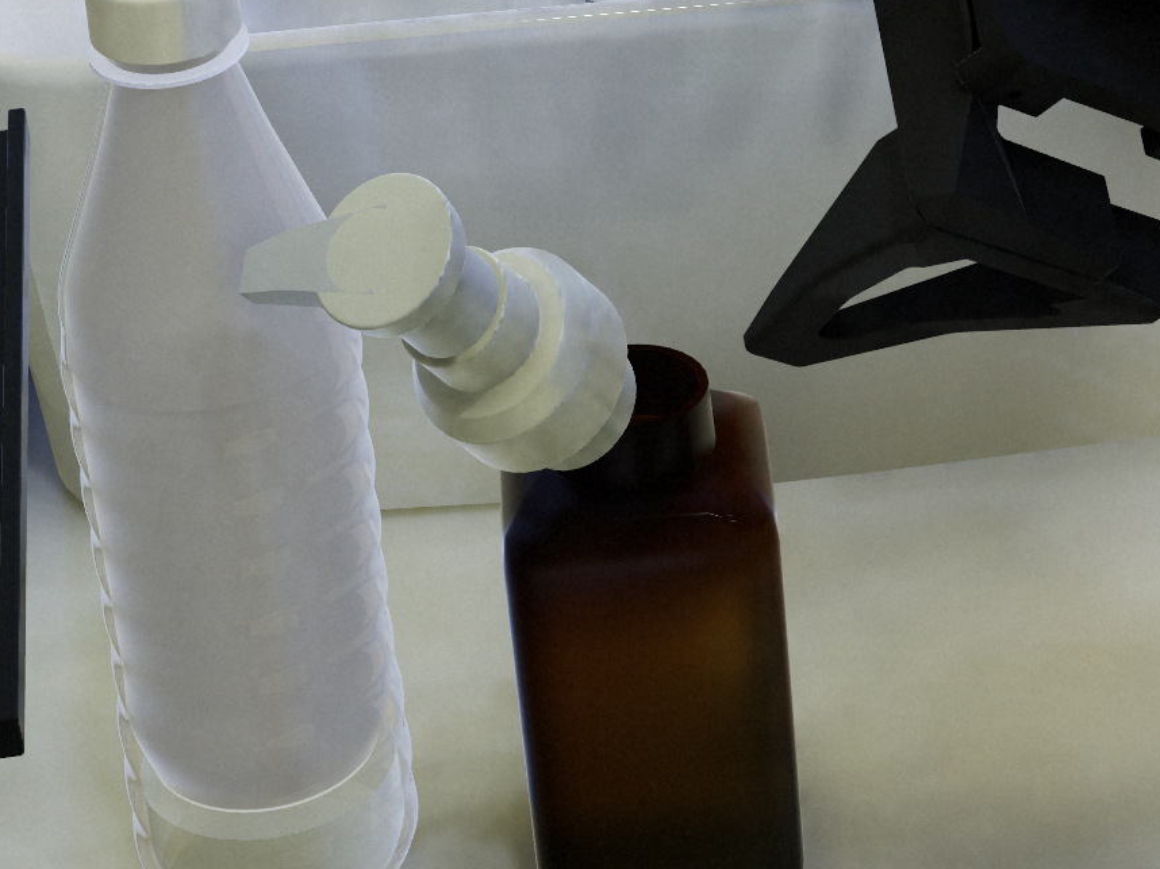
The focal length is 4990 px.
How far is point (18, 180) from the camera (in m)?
0.851
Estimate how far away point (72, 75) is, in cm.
114.4
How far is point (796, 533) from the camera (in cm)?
121.0
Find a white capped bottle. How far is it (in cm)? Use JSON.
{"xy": [153, 16], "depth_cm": 97.9}
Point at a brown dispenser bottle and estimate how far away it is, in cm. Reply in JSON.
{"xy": [610, 565], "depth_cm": 103.3}
